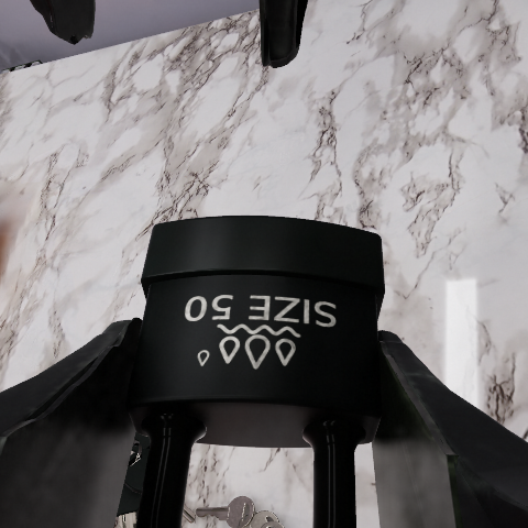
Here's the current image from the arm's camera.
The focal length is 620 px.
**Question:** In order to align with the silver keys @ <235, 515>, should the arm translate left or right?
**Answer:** Left

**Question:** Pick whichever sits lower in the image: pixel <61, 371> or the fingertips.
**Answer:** Pixel <61, 371>

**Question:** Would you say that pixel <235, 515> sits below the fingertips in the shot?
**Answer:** Yes

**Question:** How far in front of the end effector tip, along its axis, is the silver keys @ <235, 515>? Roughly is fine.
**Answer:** 1 inch

